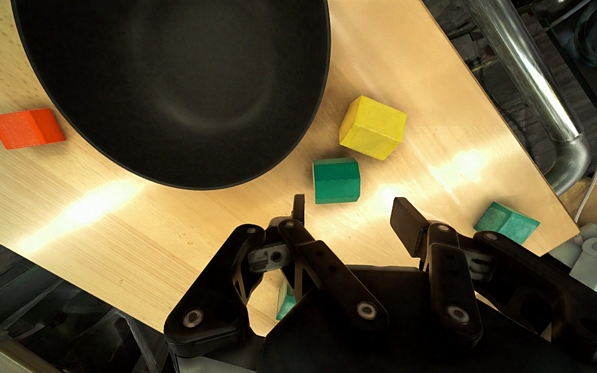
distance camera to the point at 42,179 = 228 mm.
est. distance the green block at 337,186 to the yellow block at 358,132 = 45 mm.
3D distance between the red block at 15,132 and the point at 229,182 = 193 mm.
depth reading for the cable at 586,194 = 330 mm.
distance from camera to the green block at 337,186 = 189 mm.
